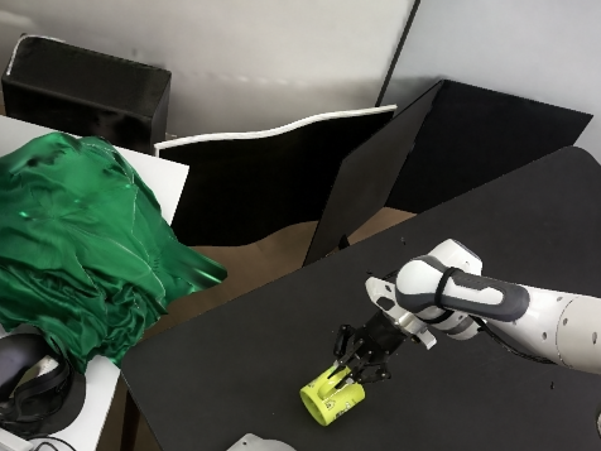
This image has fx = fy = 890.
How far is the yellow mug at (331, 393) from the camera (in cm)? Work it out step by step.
Physical size ≈ 8.1 cm
Opposite edges: (319, 376), (344, 411)
Size in the image = √((344 - 319)² + (411 - 376)²) = 43 px
Distance = focal length · physical size / size in the image = 890 · 8.1 / 43 = 167.7 cm
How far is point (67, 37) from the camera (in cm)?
266.7
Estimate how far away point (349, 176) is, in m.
2.430
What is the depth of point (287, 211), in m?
2.811
